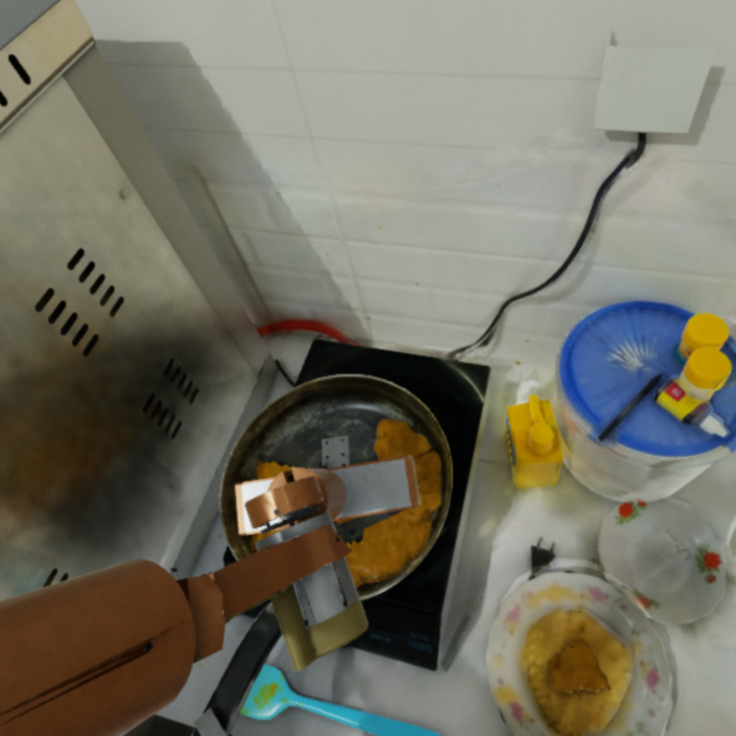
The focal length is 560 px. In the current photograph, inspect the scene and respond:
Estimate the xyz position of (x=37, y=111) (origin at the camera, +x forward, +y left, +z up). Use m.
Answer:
(0.467, 0.270, 0.211)

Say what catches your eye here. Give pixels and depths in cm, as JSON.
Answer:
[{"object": "yellow bottle", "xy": [529, 474], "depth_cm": 75.3}, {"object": "white floral bowl", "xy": [632, 553], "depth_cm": 72.5}, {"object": "white floral plate", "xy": [650, 698], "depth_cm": 62.9}, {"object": "frying pan", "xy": [281, 438], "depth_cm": 74.2}]

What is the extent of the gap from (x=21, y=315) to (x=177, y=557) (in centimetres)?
40.9

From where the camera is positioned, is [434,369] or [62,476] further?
[434,369]

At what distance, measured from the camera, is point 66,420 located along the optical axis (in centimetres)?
55.6

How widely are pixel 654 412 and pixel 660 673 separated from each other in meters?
0.293

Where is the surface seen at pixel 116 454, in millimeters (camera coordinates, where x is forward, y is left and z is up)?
(629, 268, -91)

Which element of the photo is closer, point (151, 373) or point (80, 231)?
point (80, 231)

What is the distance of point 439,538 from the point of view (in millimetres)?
678

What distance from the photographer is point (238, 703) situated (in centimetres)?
53.3

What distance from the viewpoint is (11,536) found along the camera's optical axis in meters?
0.523

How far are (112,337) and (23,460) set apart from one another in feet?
0.459

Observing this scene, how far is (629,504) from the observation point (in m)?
0.744

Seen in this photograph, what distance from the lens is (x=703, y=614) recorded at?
0.663 metres

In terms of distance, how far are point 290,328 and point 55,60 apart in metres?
0.561

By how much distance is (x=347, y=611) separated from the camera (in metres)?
0.334

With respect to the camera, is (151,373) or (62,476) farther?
(151,373)

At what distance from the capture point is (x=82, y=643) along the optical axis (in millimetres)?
196
